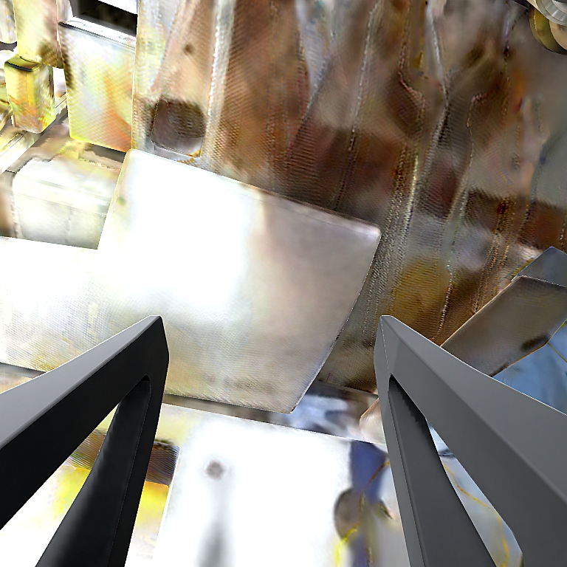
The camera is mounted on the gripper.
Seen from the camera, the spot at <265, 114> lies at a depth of 109 millimetres.
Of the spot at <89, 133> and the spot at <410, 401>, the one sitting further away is the spot at <89, 133>.
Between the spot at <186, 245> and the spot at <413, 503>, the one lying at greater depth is the spot at <186, 245>.
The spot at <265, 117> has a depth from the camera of 110 millimetres.
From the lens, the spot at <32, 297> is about 132 millimetres away.
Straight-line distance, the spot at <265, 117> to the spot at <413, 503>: 96 millimetres.
